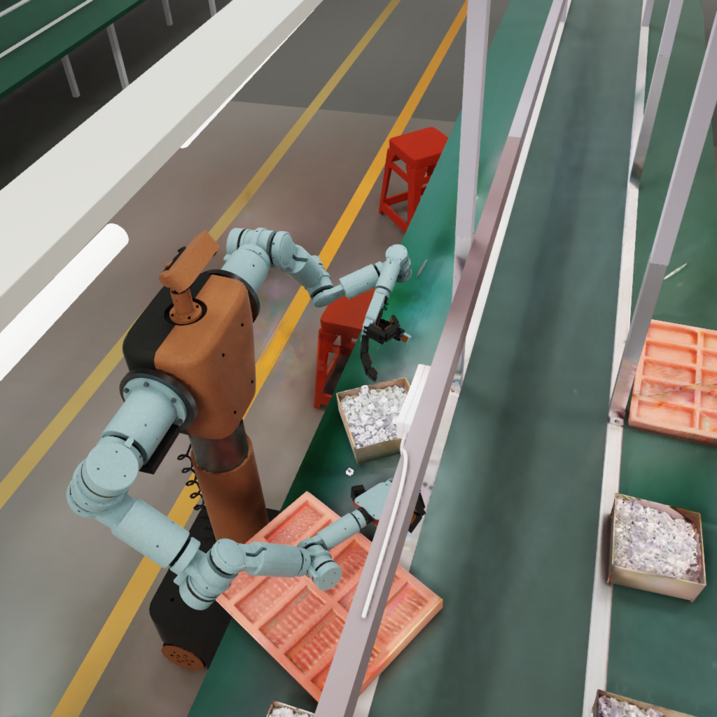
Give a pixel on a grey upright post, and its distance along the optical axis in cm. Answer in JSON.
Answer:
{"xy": [655, 281], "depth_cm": 174.5}

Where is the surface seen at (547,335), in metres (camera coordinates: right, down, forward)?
(0.592, -0.073, 2.343)

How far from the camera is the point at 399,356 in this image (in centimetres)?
228.8

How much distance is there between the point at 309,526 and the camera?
183.2 cm

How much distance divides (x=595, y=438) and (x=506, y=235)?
987 millimetres

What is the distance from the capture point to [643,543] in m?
1.689

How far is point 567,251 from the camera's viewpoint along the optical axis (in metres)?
2.663

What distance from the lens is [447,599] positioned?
1703 mm

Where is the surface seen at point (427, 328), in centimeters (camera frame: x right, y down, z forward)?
(21.9, -9.7, 237.9)

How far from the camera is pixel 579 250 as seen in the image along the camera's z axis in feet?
8.737

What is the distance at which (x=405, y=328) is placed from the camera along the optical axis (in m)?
2.384

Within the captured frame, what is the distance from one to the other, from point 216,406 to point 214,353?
0.136 meters

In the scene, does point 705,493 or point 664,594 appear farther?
point 705,493

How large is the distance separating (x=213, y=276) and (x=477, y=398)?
87.4cm

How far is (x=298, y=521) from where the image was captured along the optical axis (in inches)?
72.62

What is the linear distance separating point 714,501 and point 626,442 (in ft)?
0.848

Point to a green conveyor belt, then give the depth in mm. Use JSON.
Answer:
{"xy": [486, 498], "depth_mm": 1902}

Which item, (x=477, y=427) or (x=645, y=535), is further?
(x=477, y=427)

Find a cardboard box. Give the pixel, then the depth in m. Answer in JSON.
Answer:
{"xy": [390, 444], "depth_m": 1.962}

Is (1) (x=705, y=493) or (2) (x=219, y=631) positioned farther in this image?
(2) (x=219, y=631)
